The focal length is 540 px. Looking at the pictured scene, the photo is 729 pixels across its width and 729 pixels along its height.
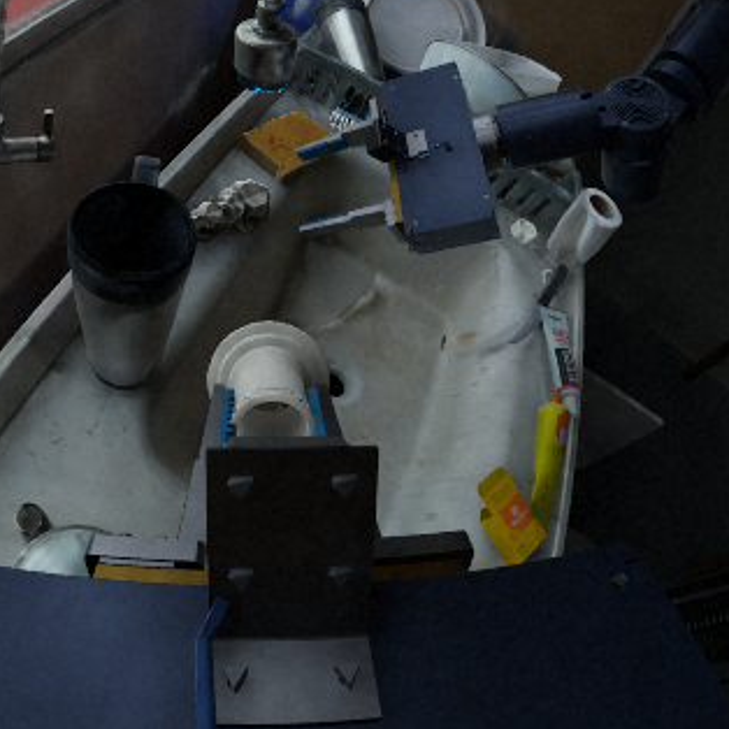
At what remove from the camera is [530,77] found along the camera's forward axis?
2.120 ft

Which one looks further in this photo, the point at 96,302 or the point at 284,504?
the point at 96,302

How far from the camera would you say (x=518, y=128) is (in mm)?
388

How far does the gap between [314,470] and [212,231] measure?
0.457 metres

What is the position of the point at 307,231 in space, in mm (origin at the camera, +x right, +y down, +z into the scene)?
(-49, -119, 466)

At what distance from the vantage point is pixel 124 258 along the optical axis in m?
0.351

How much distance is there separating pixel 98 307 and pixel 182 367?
0.531 feet

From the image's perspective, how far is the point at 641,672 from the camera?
82 millimetres

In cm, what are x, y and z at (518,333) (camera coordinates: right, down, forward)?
(18.6, -3.4, 62.9)

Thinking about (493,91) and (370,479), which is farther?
(493,91)

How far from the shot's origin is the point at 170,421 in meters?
0.447

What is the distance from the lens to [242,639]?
8.2cm

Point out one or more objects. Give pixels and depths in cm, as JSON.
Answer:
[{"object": "flexible metal tap", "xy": [277, 47], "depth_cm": 33.0}, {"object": "yellow glue tube", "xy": [553, 426], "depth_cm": 53.3}, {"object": "small yellow box", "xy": [509, 525], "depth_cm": 46.9}]

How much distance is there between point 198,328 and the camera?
461 mm

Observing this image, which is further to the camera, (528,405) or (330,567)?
(528,405)

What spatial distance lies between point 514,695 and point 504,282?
676mm

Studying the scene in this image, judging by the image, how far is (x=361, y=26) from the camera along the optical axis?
26.09 inches

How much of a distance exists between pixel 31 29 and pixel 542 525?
29.92 inches
